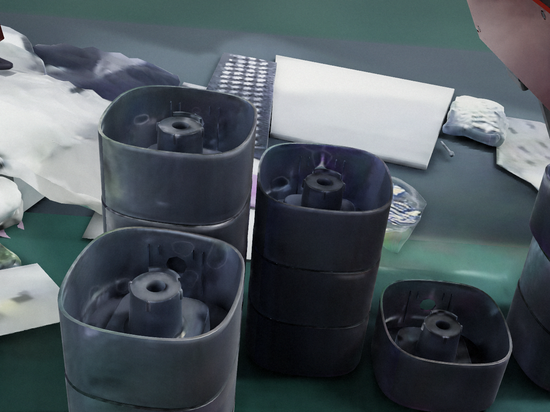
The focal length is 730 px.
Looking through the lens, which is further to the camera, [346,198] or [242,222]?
[346,198]

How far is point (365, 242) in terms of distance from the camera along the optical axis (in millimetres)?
419

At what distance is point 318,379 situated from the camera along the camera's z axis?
472 millimetres

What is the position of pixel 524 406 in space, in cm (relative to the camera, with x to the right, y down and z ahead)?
(16.0, 12.9, 46.7)

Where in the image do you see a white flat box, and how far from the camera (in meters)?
[360, 112], 0.837 meters

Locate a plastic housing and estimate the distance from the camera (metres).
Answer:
(141, 151), 0.359 metres

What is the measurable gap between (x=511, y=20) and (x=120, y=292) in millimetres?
251

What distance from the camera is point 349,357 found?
1.535ft

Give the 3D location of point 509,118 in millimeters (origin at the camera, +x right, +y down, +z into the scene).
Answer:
(277, -103, 858)

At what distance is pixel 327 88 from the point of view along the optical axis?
89.0 centimetres

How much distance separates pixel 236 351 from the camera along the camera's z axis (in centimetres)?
36.5

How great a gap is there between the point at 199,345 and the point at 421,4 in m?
1.081

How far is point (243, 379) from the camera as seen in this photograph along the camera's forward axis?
0.467m

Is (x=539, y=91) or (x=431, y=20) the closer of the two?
(x=539, y=91)

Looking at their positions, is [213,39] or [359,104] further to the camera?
[213,39]

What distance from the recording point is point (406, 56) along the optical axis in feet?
3.380

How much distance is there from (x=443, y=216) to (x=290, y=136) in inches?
7.51

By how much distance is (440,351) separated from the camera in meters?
0.465
